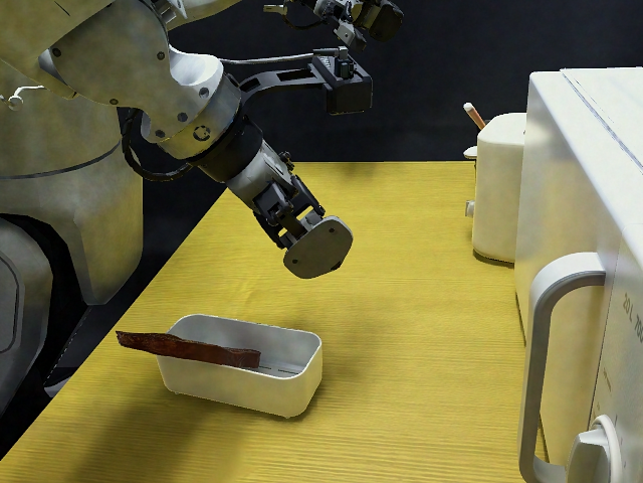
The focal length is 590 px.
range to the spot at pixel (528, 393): 34.9 centimetres.
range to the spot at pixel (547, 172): 47.7 centimetres.
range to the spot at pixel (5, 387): 77.4 centimetres.
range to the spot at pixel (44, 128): 62.8 centimetres.
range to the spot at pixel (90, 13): 34.2 centimetres.
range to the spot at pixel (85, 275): 71.9 centimetres.
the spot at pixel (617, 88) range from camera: 49.1 centimetres.
